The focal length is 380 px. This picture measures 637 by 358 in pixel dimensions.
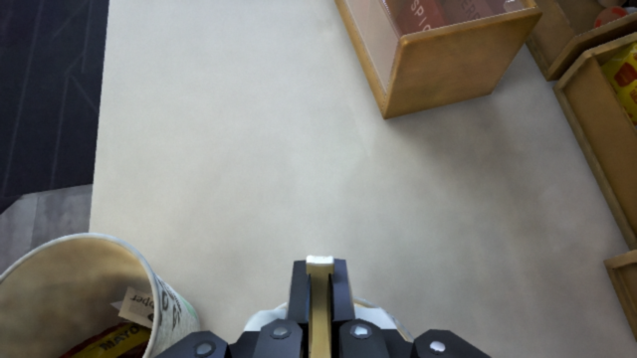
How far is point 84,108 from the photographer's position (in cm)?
141.3

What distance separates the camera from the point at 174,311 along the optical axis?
0.21m

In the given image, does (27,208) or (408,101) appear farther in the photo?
(27,208)

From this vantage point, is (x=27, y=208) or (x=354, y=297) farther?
(x=27, y=208)

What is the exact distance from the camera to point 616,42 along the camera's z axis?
311mm

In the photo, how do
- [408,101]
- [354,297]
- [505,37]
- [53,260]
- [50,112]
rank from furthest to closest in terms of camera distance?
[50,112]
[408,101]
[505,37]
[53,260]
[354,297]

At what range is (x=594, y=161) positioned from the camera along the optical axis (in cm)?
32.2

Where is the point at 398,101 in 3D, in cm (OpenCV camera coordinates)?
(7.0, -6.8, 32.9)

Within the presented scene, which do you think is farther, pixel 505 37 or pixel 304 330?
pixel 505 37

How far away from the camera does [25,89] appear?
145.6 cm

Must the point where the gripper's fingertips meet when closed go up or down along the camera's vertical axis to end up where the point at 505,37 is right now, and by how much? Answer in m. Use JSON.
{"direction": "up", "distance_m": 0.149}

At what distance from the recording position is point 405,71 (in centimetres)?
29.3

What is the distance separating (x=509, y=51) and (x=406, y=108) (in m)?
0.09

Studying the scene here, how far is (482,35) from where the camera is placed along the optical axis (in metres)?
0.28

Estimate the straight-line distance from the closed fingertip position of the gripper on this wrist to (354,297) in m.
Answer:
0.04

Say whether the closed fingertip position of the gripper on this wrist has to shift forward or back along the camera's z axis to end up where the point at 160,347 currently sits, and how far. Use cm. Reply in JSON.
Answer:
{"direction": "forward", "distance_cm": 4.2}

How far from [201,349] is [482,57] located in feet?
0.99

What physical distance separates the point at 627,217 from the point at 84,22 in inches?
76.29

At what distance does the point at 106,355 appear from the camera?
0.21 metres

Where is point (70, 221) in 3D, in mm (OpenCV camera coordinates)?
(-811, 138, 1225)

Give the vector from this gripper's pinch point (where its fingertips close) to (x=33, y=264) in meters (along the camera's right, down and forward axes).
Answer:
(-0.145, 0.003, 0.045)

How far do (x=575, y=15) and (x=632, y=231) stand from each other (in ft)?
0.78

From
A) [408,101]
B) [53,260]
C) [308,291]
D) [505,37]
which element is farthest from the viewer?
[408,101]

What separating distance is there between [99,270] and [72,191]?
1260mm

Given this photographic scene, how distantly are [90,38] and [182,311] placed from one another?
1.73 metres

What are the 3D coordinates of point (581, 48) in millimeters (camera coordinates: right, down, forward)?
(232, -116, 331)

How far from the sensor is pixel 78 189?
127.3 centimetres
